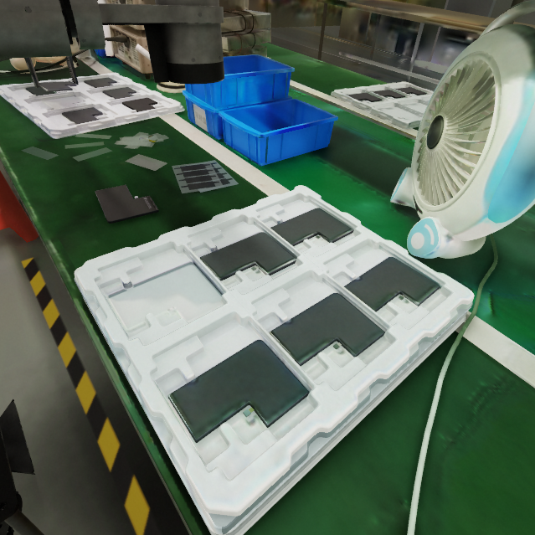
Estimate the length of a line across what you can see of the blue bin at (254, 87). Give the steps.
True size: about 23.0 cm
Edge pixels: (185, 88), (294, 71)
Size in the image = sqrt((294 - 185)^2 + (88 - 71)^2) = 110 px
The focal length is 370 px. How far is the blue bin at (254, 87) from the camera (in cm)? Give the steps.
Distance = focal length * true size / size in the image = 370 * 23.0 / 110 = 77.4 cm
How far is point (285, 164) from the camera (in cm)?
68.4
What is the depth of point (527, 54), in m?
0.354
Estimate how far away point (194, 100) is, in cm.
72.9
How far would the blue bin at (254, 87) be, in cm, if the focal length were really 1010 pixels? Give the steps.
Distance = focal length * true size / size in the image = 1010 * 23.0 / 110 = 211.2 cm
